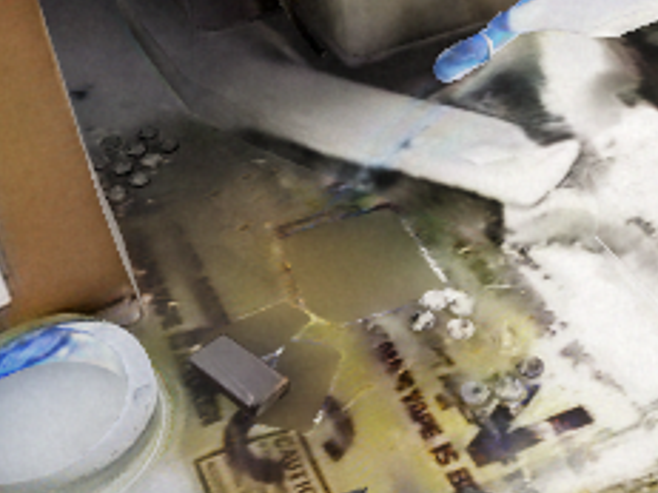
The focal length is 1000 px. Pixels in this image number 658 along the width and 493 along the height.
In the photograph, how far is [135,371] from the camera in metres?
0.361

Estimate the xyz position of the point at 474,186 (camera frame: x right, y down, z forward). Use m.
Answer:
(0.061, -0.025, 0.419)

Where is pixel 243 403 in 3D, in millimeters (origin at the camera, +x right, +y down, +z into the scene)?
(-31, 57, 359)

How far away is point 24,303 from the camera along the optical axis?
382mm

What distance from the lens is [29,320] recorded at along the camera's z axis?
38.7cm

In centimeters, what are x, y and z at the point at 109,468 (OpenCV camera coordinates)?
(-7.3, 7.4, 33.4)

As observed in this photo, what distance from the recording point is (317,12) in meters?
0.520

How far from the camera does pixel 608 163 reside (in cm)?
40.9

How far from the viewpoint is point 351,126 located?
46.4 cm

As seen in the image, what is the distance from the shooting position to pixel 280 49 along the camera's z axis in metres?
0.522

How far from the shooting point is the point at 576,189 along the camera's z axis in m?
0.409

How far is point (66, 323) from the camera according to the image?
385mm
